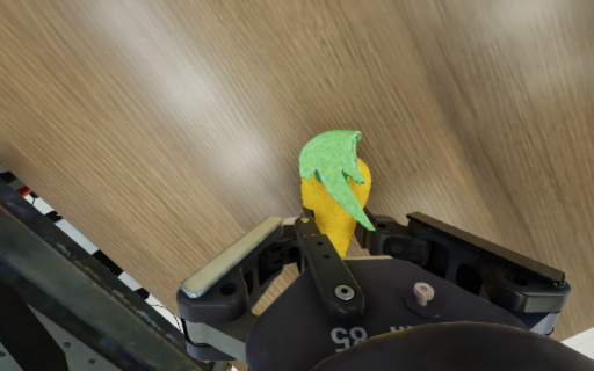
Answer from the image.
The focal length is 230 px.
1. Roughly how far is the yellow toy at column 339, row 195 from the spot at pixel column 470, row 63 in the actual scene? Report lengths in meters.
0.139
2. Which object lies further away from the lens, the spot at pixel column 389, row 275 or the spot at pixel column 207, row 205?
spot at pixel column 207, row 205
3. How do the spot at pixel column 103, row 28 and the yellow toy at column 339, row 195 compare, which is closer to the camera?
yellow toy at column 339, row 195
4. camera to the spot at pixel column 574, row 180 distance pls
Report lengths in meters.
0.179
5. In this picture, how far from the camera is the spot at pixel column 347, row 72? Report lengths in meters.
0.150
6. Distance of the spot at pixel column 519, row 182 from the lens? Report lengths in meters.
0.178
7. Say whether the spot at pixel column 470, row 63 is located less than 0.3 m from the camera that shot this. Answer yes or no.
yes
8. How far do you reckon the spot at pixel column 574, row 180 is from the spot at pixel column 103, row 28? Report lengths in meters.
0.353
